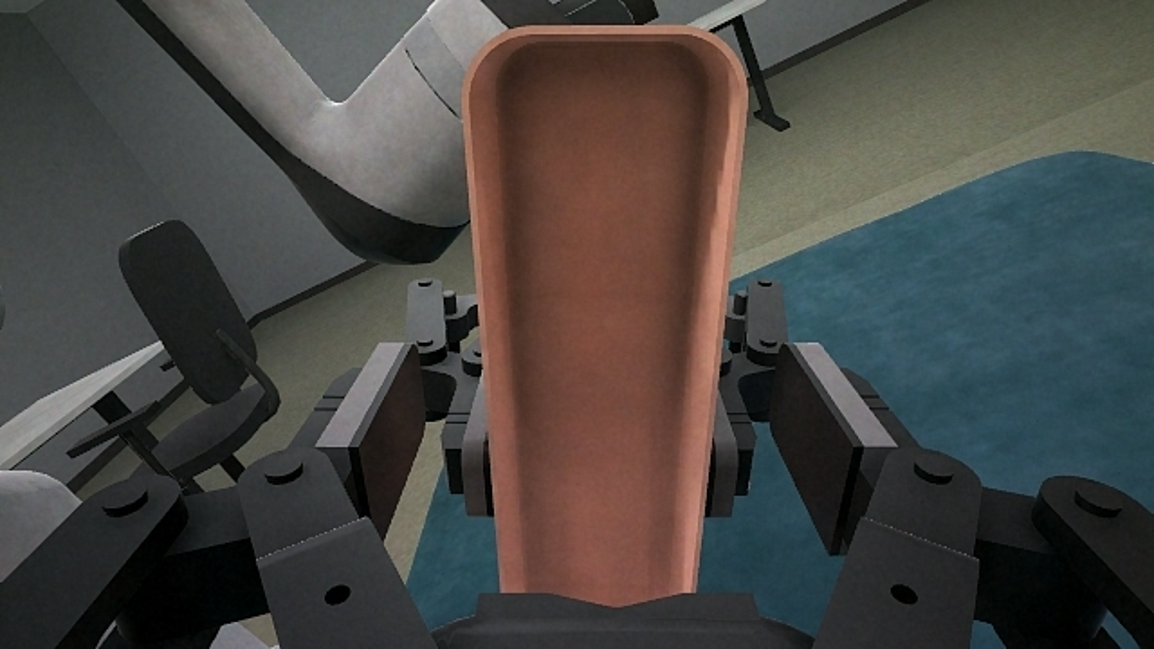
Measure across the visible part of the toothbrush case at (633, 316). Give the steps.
Real size ≈ 4.6 cm
Endpoints: (478, 316), (724, 316)
Size in the image = 724 − 478 = 246 px
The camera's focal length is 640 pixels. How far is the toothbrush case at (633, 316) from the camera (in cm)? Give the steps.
Depth = focal length × real size ÷ size in the image = 640 × 4.6 ÷ 246 = 12.0 cm
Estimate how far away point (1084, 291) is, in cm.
45.7
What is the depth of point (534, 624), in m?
0.068
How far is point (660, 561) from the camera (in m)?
0.174
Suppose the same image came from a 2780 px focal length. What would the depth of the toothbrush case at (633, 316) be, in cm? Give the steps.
Depth = focal length × real size ÷ size in the image = 2780 × 4.6 ÷ 246 = 52.0 cm
